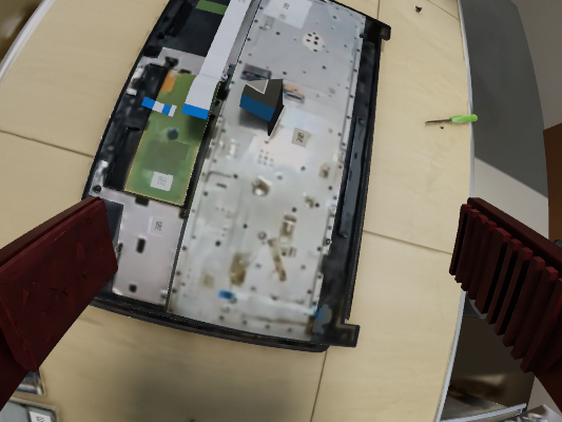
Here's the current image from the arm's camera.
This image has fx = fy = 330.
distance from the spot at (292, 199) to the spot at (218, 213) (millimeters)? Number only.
62
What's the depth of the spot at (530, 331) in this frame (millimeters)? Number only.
45
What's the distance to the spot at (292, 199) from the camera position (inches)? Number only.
10.8
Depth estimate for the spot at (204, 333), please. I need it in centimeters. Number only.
24.2
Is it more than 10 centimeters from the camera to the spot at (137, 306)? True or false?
True
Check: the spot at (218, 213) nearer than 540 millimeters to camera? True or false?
True
